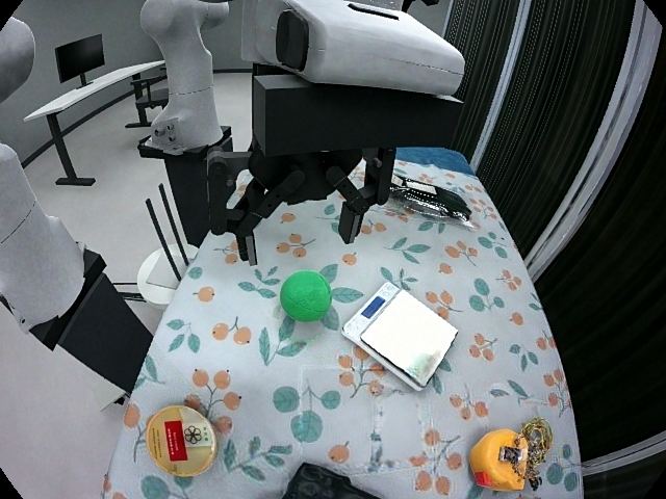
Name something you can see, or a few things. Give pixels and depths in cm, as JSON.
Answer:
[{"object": "silver digital scale", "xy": [396, 332], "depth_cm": 31.7}, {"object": "orange tape measure", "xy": [494, 468], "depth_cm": 18.5}, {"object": "green ball", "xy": [297, 295], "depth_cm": 29.2}]

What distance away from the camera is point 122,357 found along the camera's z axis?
378mm

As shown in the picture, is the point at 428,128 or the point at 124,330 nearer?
the point at 428,128

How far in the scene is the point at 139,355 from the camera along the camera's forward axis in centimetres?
43.5

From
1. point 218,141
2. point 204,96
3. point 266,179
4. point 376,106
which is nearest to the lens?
point 376,106

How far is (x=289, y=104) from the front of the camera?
0.264 feet

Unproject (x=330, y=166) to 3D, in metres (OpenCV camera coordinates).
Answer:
(-0.002, -0.055, 0.177)

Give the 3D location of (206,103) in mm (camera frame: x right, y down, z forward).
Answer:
(-294, -340, 528)

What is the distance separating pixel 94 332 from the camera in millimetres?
306

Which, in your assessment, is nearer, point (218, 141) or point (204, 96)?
point (204, 96)

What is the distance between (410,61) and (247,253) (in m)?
0.19

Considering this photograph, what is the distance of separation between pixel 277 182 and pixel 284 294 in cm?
15.9

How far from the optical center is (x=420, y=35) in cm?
7.4

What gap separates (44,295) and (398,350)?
18.60 inches

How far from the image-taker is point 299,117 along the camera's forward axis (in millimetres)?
85

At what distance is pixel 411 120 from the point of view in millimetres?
103

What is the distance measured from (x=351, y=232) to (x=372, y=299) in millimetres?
139

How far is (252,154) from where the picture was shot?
16.1cm
